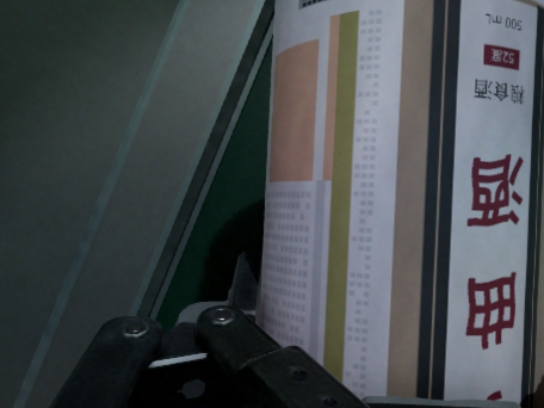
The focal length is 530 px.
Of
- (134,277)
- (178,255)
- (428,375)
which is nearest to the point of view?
(428,375)

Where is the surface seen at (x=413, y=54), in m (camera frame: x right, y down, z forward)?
(0.029, -0.031, 0.109)

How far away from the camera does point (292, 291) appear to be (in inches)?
4.76

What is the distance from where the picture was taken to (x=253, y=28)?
231 mm

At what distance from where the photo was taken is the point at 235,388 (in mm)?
120

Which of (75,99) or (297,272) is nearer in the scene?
(297,272)

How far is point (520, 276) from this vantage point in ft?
0.37

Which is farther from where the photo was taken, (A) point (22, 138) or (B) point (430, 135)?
(A) point (22, 138)

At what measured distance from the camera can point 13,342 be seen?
0.25 m

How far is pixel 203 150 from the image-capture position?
0.23m

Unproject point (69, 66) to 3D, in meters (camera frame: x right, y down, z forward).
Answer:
(-0.095, -0.065, 0.250)

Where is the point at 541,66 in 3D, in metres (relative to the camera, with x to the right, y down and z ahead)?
(0.060, -0.031, 0.116)

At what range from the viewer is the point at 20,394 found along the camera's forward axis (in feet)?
0.76

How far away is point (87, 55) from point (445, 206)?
0.657 feet

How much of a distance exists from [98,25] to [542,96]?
20.4 cm

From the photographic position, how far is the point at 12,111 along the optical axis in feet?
0.82

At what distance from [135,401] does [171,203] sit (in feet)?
0.42

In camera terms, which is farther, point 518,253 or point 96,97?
point 96,97

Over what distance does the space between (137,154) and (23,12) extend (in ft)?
0.30

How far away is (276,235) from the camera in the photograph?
12.7 cm

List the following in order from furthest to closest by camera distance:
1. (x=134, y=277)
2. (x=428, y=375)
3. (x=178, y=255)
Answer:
(x=178, y=255) > (x=134, y=277) > (x=428, y=375)

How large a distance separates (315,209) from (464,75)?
0.137 ft
